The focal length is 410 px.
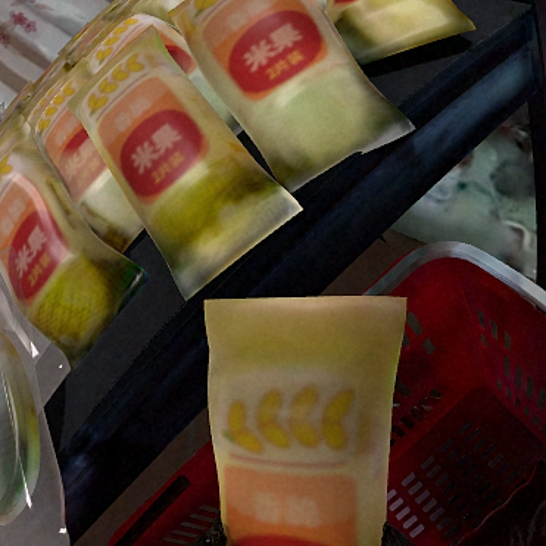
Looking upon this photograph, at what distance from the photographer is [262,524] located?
67mm

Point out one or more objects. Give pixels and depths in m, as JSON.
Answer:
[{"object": "yellow snack packet", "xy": [300, 532], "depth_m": 0.065}]

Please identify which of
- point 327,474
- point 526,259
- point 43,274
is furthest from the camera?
point 526,259

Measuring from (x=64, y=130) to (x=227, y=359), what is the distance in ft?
0.424

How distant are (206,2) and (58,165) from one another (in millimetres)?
83

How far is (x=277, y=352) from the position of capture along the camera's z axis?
0.073 metres

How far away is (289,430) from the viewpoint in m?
0.065

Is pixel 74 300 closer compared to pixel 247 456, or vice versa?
pixel 247 456

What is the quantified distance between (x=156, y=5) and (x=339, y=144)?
0.116 metres

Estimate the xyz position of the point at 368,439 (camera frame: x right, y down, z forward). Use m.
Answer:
(0.016, 0.028, 0.065)

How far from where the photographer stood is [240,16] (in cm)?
11.7

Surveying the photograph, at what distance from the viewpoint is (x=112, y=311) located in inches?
5.58

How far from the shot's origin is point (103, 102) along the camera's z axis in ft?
0.391

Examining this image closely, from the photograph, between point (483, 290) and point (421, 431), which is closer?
point (483, 290)

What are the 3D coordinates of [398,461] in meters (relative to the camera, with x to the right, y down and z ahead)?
(0.122, 0.183, 0.363)

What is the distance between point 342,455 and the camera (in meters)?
0.064

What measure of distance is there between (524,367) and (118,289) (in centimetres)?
24.7

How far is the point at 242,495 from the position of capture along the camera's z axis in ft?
0.227
